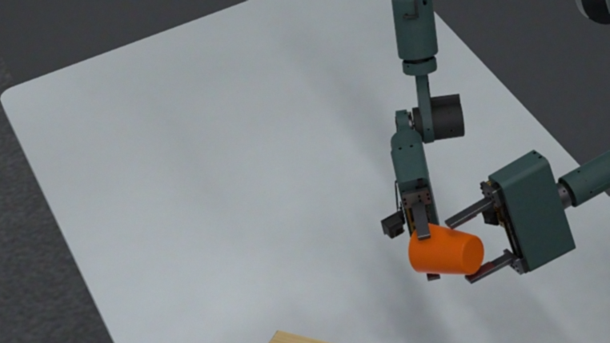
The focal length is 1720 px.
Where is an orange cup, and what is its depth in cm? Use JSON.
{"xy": [451, 258], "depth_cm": 231.9}
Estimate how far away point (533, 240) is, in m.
2.351
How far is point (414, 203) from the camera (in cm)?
238.8
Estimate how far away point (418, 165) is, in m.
2.395
